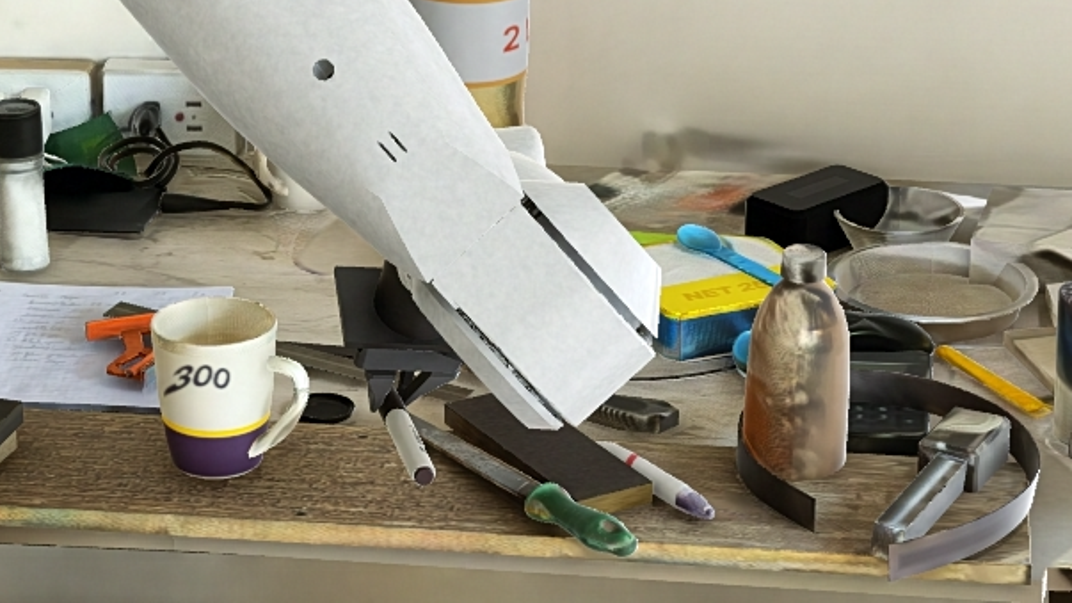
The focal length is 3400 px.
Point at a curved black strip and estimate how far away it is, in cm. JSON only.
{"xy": [879, 388], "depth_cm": 240.4}
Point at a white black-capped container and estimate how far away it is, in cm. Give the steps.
Location: (24, 198)
Edges: (17, 163), (23, 273)
Size in pixels = √((23 - 17)² + (273 - 163)²) = 110 px
Physical size ≈ 9.2 cm
Depth = focal length · physical size / size in pixels = 3400 · 9.2 / 110 = 284.4 cm
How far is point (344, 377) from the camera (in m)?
2.510
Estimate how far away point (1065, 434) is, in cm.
237.6
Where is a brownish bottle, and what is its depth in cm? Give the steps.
Location: (797, 404)
Edges: (792, 480), (802, 283)
Size in pixels = √((802 - 792)² + (480 - 283)²) = 197 px
Physical size ≈ 13.7 cm
Depth = focal length · physical size / size in pixels = 3400 · 13.7 / 197 = 236.4 cm
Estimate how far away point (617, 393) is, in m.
2.476
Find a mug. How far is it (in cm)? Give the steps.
Location: (189, 337)
Edges: (220, 297), (245, 472)
Size in pixels = √((245 - 220)² + (472 - 297)²) = 177 px
Physical size ≈ 12.2 cm
Depth = focal length · physical size / size in pixels = 3400 · 12.2 / 177 = 234.4 cm
